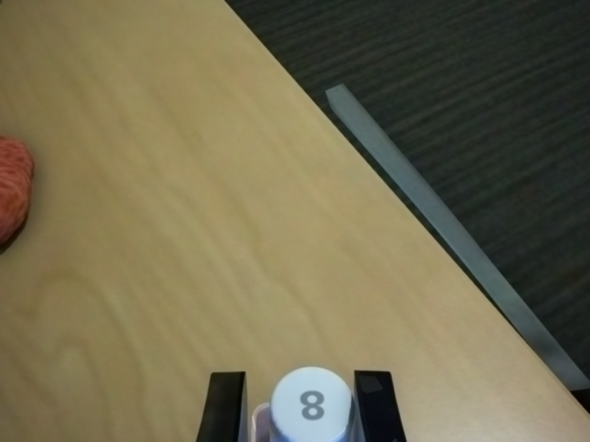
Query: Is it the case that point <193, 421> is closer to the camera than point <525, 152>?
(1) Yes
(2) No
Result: (1)
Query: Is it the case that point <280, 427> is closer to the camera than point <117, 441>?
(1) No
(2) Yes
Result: (2)
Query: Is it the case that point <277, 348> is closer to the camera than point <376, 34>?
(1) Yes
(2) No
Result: (1)
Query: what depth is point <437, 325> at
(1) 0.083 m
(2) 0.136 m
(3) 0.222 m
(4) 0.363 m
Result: (3)
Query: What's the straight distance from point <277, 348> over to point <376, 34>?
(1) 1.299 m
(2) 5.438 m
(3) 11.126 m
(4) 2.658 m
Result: (1)
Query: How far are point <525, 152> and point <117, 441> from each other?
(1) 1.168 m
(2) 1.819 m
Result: (1)
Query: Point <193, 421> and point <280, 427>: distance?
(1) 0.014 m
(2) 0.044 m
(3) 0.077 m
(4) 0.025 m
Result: (3)
